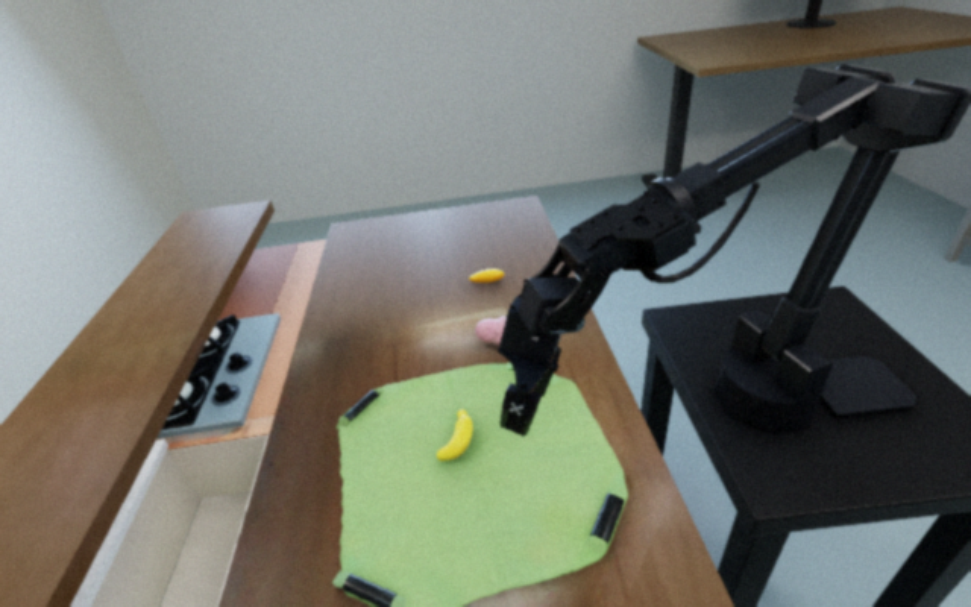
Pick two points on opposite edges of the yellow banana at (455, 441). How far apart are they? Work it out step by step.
Physical span ≈ 5.8 cm
Opposite edges: (446, 461), (468, 417)
Span in the image = √((468 − 446)² + (461 − 417)²) = 49 px
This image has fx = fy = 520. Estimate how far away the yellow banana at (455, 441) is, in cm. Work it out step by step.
Depth = focal length × physical span ÷ span in the image = 520 × 5.8 ÷ 49 = 61.6 cm
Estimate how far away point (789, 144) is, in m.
0.39
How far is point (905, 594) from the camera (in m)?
0.65
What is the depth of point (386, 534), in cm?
51.9
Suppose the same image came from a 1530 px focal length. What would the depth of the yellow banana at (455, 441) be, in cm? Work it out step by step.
Depth = focal length × physical span ÷ span in the image = 1530 × 5.8 ÷ 49 = 181.1 cm
